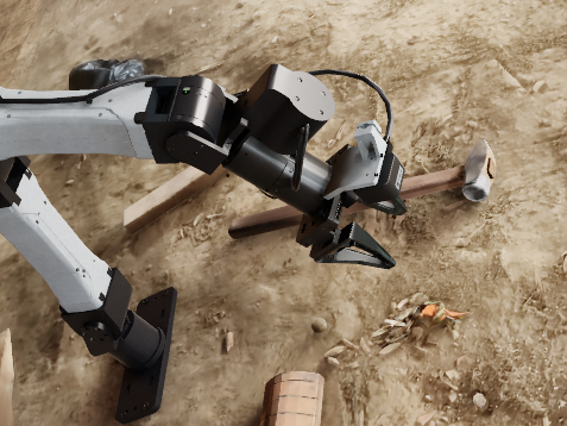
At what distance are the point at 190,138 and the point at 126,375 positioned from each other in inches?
18.94

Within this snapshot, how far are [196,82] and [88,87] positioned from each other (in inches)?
37.26

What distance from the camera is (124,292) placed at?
1.114m

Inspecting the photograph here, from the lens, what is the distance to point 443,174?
3.394 ft

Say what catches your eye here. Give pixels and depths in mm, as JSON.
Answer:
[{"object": "grooved wooden block", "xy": [300, 425], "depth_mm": 929}, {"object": "hammer", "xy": [480, 164], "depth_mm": 998}, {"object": "light wooden stick", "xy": [142, 210], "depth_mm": 1399}]

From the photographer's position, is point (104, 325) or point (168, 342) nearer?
point (104, 325)

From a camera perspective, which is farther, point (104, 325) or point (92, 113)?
point (104, 325)

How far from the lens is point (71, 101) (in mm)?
845

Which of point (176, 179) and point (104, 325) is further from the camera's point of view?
point (176, 179)

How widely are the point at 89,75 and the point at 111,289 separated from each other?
0.774m

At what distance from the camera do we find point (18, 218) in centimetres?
95.7

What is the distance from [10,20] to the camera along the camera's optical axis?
258.4 cm

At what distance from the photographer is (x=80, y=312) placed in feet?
3.529

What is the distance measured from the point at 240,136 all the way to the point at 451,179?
0.297 m

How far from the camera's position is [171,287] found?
1.243 meters

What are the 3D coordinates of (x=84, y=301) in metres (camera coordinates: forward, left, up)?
(1.060, 0.239, -0.107)

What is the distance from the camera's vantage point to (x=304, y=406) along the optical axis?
94.4 centimetres

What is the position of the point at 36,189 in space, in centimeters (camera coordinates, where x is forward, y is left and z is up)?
(98.1, 27.4, 2.6)
